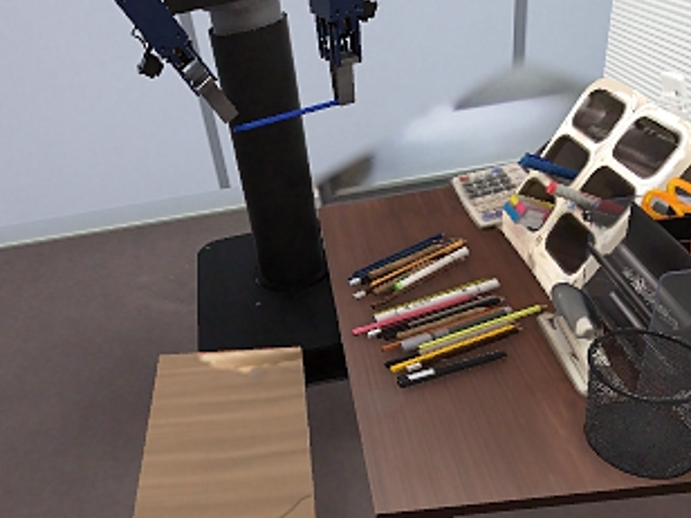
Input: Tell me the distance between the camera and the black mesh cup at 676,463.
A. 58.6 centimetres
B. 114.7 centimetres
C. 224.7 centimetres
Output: A.
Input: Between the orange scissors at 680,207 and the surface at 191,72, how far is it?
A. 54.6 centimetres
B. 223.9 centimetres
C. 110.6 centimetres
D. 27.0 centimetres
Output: A.
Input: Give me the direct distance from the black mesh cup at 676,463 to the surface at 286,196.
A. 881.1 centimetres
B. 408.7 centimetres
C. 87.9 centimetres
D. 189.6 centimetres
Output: C.
